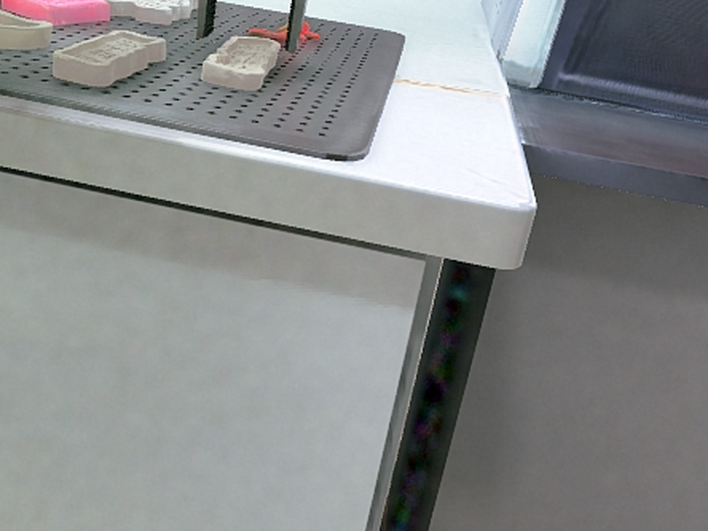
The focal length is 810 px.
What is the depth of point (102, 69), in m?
0.478
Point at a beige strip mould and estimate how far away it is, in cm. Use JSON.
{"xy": [255, 58], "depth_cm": 56.6}
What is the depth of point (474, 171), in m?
0.439
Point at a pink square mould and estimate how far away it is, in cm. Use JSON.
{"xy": [72, 11], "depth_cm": 63.0}
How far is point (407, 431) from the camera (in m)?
1.238
